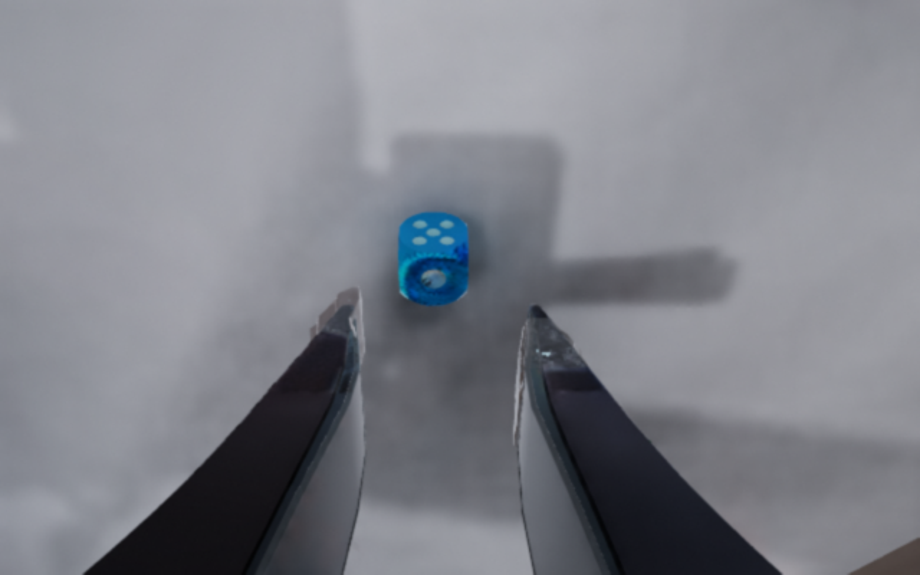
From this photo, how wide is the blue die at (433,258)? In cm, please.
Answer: roughly 1.2 cm
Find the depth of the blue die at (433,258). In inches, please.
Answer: roughly 5.0 in
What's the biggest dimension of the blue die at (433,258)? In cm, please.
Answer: roughly 1.7 cm
